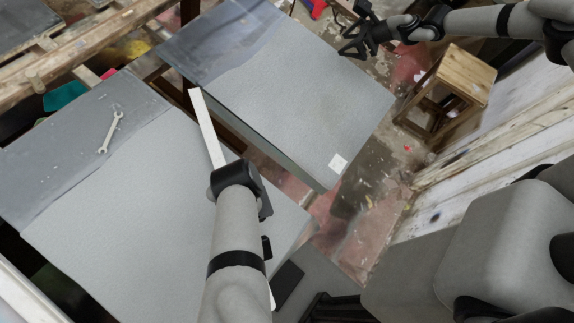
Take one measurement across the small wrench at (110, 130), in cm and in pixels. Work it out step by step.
Physical size ≈ 9.3 cm
Opposite edges: (102, 150), (118, 115)
Size in the image = √((118 − 102)² + (150 − 115)²) = 38 px
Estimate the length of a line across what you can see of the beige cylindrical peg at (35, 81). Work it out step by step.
Physical size ≈ 6.3 cm
Opposite edges: (28, 68), (42, 93)
Size in the image = √((42 − 28)² + (93 − 68)²) = 29 px
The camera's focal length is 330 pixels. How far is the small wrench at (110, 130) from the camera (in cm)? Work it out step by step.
Depth = focal length × physical size / size in the image = 330 × 9.3 / 38 = 80.8 cm
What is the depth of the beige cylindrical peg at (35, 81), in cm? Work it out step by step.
Depth = focal length × physical size / size in the image = 330 × 6.3 / 29 = 71.7 cm
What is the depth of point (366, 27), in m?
0.865
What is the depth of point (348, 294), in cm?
147.0
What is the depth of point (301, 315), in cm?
138.2
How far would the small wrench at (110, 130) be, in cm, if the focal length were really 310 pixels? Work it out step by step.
Depth = focal length × physical size / size in the image = 310 × 9.3 / 38 = 75.9 cm
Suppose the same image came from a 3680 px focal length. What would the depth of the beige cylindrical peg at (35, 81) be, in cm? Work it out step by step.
Depth = focal length × physical size / size in the image = 3680 × 6.3 / 29 = 799.4 cm
